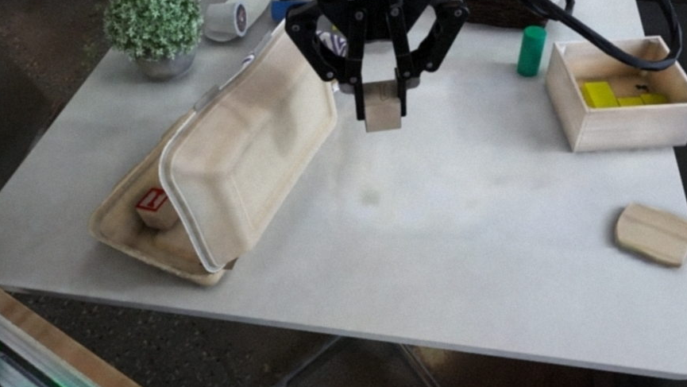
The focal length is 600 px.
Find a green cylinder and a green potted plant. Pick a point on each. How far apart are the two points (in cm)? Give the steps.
Green cylinder: pixel (532, 36), depth: about 75.2 cm
Green potted plant: pixel (144, 21), depth: about 73.8 cm
Gap across the image: about 48.4 cm
Depth gap = 75.2 - 73.8 = 1.4 cm
Distance = sqrt(gap across the image^2 + depth gap^2) = sqrt(48.4^2 + 1.4^2) = 48.4 cm
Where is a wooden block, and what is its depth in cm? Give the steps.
Pixel: (389, 107)
Edge pixels: (379, 81), (384, 130)
Size in pixels = sqrt((384 - 379)^2 + (130 - 81)^2) = 49 px
Physical size: about 4.1 cm
Distance from the camera = focal length * physical size / size in pixels = 600 * 4.1 / 49 = 50.2 cm
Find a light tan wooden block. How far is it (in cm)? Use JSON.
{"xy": [638, 224], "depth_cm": 61.1}
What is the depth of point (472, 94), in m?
0.773
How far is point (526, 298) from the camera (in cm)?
56.8
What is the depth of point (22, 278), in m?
0.603
